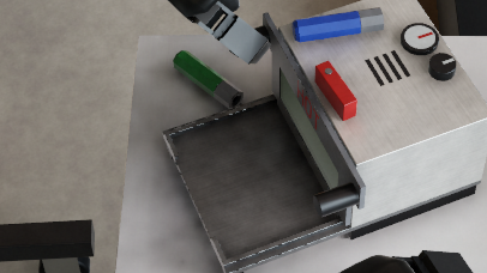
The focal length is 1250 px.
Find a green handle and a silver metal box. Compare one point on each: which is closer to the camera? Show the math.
Green handle: at (180, 60), depth ≈ 117.2 cm
Silver metal box: at (427, 134), depth ≈ 99.1 cm
Comparison: 99.1 < 117.2
Answer: silver metal box
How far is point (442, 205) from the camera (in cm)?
108.2
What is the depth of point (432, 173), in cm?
103.0
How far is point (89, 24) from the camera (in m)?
2.21
